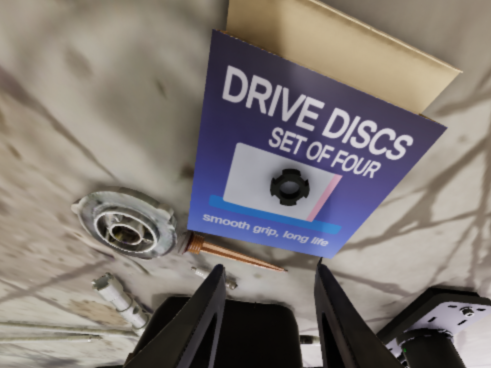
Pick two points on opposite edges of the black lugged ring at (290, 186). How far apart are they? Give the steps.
Physical span ≈ 2.0 cm
Edge pixels: (277, 197), (301, 178)
Apparent span = √((301 - 277)² + (197 - 178)²) = 31 px
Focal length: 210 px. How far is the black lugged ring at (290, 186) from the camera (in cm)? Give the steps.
Distance from the camera = focal length × physical span / apparent span = 210 × 2.0 / 31 = 13.5 cm
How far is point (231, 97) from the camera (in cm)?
10.5
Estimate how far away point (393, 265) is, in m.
0.232
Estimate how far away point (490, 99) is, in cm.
12.7
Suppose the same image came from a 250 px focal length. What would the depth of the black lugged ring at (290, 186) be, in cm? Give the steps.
Distance from the camera = focal length × physical span / apparent span = 250 × 2.0 / 31 = 16.1 cm
